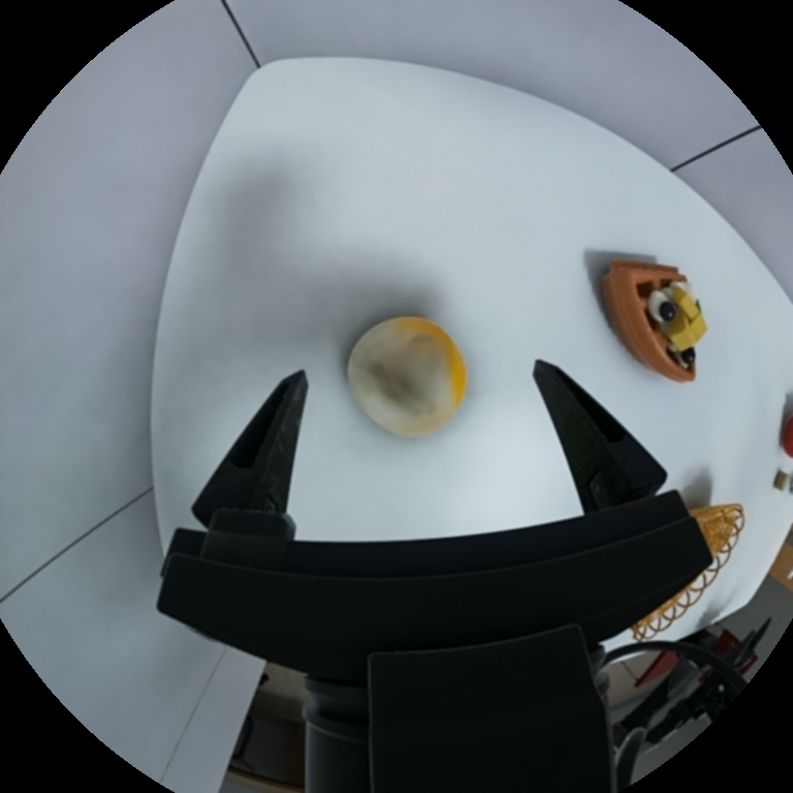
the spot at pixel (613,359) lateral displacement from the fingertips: right 6in
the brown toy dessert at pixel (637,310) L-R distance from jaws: right 6in
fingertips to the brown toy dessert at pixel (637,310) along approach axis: 2in
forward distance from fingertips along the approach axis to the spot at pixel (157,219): 4in
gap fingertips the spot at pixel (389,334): 2in
